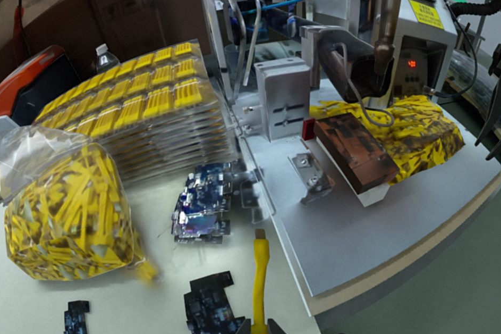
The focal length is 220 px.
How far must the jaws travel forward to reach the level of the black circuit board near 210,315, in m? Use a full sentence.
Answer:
Along the gripper's pointing direction, the black circuit board near 210,315 lies ahead of the fingertips by 0.050 m.
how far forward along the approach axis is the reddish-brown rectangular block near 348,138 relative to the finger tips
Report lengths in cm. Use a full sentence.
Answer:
Projected onto the approach axis, the distance from the fingertips to the reddish-brown rectangular block near 348,138 comes to 9.1 cm.
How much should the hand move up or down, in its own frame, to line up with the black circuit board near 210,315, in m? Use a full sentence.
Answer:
The up/down move of the end effector in its own frame that lines it up with the black circuit board near 210,315 is 0.034 m down.
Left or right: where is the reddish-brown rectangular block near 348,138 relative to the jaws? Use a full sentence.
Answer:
To bring the tool in line with the reddish-brown rectangular block near 348,138, nudge it right.
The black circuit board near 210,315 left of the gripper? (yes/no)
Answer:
Yes
